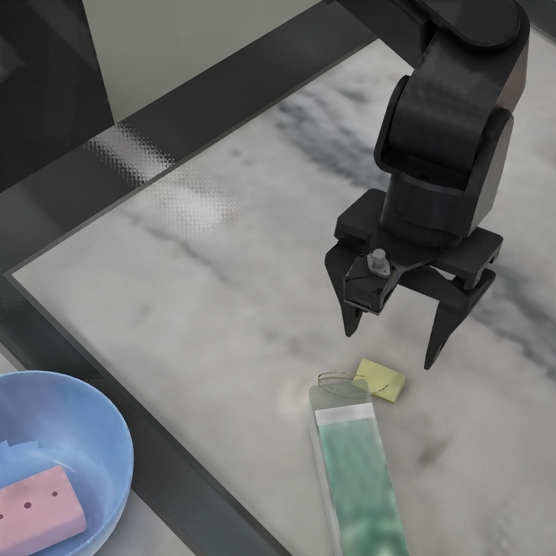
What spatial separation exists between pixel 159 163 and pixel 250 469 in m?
0.309

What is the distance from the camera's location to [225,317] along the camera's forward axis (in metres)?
0.948

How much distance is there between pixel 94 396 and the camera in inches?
32.60

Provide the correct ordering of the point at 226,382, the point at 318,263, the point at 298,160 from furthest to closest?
the point at 298,160, the point at 318,263, the point at 226,382

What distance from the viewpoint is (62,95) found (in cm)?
128.8

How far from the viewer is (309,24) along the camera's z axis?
116.1 centimetres

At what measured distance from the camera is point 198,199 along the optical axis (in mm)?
1024

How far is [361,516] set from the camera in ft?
2.579

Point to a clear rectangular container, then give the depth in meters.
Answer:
[369,528], 0.781 meters

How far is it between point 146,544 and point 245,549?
6.7cm

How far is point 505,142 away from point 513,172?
0.253 metres

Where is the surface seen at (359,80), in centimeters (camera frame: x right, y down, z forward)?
(7.4, -17.8, 111.1)

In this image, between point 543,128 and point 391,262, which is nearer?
point 391,262

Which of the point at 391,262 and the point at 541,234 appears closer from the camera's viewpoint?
the point at 391,262

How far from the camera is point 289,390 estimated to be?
906 mm

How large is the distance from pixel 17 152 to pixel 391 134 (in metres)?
0.563

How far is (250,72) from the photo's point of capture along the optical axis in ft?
3.677

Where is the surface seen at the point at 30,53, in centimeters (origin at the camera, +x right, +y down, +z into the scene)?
(-26.8, -24.3, 133.0)
